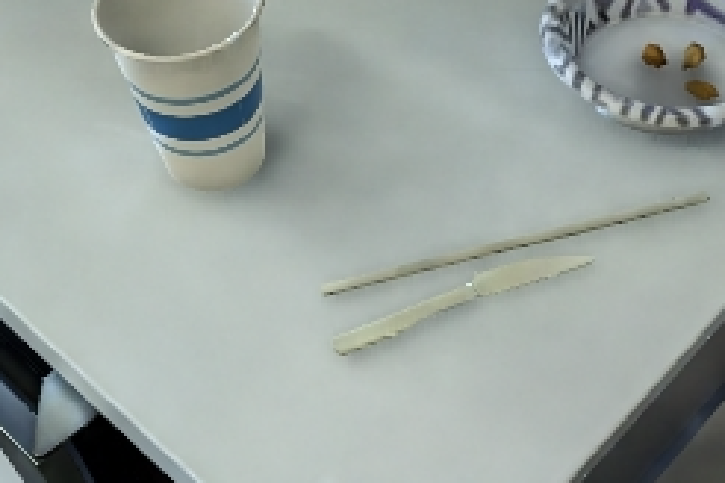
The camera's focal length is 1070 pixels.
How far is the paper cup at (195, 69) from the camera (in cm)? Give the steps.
True span ≈ 7.3 cm
Edges: (121, 69), (262, 69)
Apparent span = 262 − 121 = 141 px
Distance from the camera = focal length × true span / apparent span = 1070 × 7.3 / 141 = 55.4 cm
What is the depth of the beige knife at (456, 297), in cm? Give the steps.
True span ≈ 13.6 cm
Edges: (333, 344), (568, 256)
Apparent span = √((568 − 333)² + (344 − 256)²) = 251 px
Distance from the camera = focal length × true span / apparent span = 1070 × 13.6 / 251 = 58.0 cm
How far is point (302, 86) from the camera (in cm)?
66.4
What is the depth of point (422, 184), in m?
0.611
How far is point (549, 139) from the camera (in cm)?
62.4
